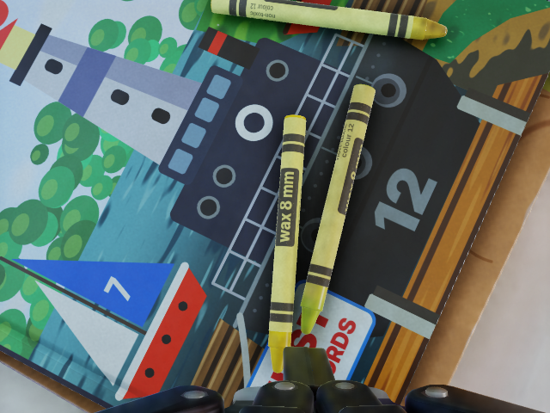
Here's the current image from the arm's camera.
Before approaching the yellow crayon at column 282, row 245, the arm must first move 0.6 centimeters left and 3.5 centimeters up.
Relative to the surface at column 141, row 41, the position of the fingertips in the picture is lower.
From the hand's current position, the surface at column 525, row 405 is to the right.
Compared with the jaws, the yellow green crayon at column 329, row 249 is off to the right.
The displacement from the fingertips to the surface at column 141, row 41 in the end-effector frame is 6.1 centimeters left, 11.3 centimeters up and 6.9 centimeters forward.
